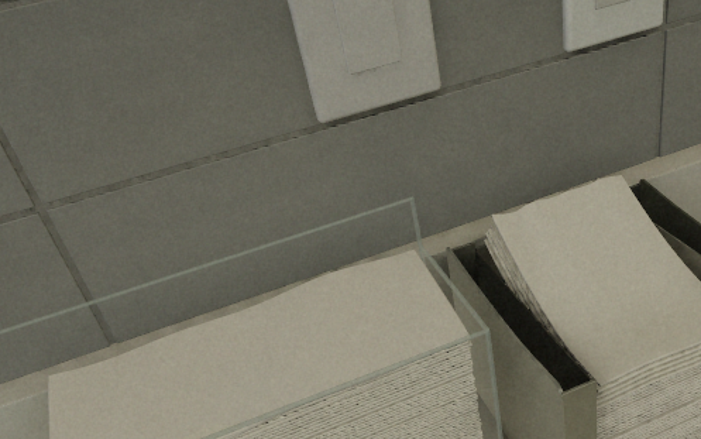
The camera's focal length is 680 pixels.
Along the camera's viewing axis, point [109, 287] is 16.3 inches out.
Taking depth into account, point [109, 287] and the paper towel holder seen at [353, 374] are 6.4 inches apart.
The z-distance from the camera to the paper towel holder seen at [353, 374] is 13.5 inches.
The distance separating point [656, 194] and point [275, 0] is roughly 10.6 inches.
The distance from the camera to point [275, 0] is 14.5 inches.
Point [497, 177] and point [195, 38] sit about 8.3 inches from each other.
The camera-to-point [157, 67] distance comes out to 14.5 inches.
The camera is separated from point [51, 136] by 14.5 inches.
